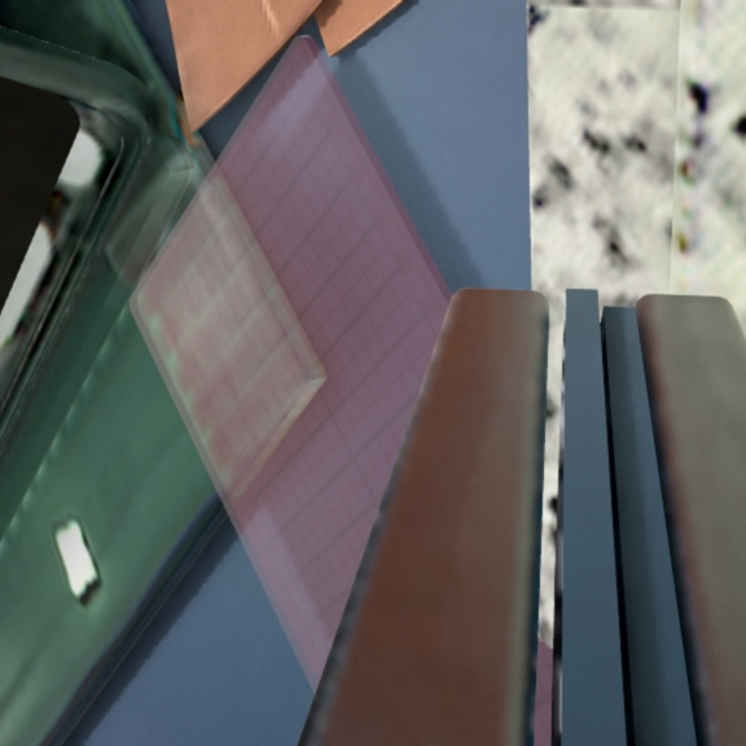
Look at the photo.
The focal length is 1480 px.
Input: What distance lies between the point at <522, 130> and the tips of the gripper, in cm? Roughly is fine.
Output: 16 centimetres.
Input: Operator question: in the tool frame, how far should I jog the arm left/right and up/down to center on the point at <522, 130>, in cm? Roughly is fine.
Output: 1 centimetre to the left and 1 centimetre down.
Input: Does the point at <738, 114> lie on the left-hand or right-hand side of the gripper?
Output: Right.
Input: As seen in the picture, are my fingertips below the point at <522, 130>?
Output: Yes.
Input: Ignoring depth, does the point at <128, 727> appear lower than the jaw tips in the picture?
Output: Yes.
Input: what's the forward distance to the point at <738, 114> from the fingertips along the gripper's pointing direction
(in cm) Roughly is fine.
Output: 2 centimetres.
